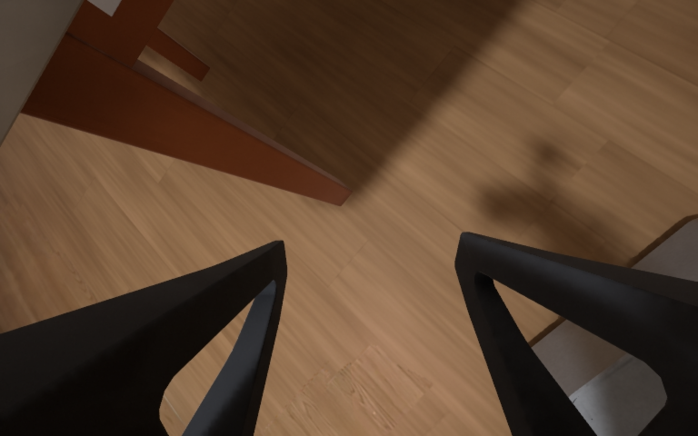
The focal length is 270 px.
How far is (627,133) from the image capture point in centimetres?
64.1

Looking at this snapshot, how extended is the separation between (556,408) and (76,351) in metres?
0.087

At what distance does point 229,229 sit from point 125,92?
2.533 feet

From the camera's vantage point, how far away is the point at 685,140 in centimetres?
61.1

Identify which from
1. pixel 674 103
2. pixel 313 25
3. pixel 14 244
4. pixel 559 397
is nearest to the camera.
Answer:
pixel 559 397

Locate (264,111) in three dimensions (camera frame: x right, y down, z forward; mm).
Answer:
(-283, -359, 918)

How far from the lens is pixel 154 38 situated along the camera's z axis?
2.643 feet

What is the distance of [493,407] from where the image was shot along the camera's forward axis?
68.9 centimetres

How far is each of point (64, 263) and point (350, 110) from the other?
53.30 inches

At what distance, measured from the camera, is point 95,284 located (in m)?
1.096

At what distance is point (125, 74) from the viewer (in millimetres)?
204

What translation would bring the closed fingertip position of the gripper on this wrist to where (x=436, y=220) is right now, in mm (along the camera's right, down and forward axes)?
(233, -6, 653)

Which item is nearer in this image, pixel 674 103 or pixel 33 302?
pixel 674 103

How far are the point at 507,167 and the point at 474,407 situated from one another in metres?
0.623

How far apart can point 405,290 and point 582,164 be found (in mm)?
534

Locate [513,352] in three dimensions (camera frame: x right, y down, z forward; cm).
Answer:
(4.2, 3.4, 6.9)

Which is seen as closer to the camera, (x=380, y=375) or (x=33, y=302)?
(x=380, y=375)

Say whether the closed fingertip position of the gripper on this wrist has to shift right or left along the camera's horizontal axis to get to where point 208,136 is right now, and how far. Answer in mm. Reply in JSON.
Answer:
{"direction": "left", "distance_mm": 160}

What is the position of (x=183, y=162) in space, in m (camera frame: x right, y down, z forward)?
(-0.610, -0.205, 1.004)

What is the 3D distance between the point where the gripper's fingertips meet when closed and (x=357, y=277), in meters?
0.725

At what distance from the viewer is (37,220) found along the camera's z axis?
1215mm

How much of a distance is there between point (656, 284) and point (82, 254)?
158.4 centimetres

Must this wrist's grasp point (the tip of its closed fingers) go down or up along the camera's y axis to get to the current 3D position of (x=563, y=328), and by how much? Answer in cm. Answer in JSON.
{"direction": "down", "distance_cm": 22.8}

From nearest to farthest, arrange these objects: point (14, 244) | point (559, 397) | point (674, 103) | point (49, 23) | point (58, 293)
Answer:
point (559, 397)
point (49, 23)
point (674, 103)
point (58, 293)
point (14, 244)

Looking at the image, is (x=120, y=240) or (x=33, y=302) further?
(x=33, y=302)

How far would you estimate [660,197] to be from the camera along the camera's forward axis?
2.030 ft

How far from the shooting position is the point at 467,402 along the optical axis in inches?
27.78
